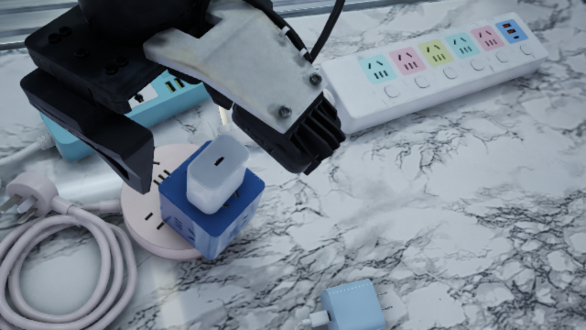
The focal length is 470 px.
How far does the blue cube plug at x=181, y=212 sit from the spot at x=412, y=43? Answer in centimeters. Answer in a sentence.
Answer: Measured in 3D, the distance from the spot at x=412, y=43 to the blue cube plug at x=181, y=212 is 35.0 centimetres.
which is nearer, the white plug adapter at x=203, y=179 or the usb plug at x=324, y=319
Answer in a sentence.
Answer: In this photo, of the white plug adapter at x=203, y=179 and the usb plug at x=324, y=319, the one closer to the camera is the white plug adapter.
Is the light blue plug adapter at x=346, y=298 more distant from the camera than 70 centimetres?
Answer: no
Please verify whether the lens is less than 20 centimetres from the white power strip at x=391, y=71.
Answer: no
Could you check if the blue cube plug at x=181, y=212 is closer to the camera than 14 centimetres?
Answer: no
The spot at x=583, y=217: more than 20 centimetres from the lens or not?
Answer: yes
camera to the spot at x=269, y=217 longer than camera to the spot at x=412, y=43?
Answer: no
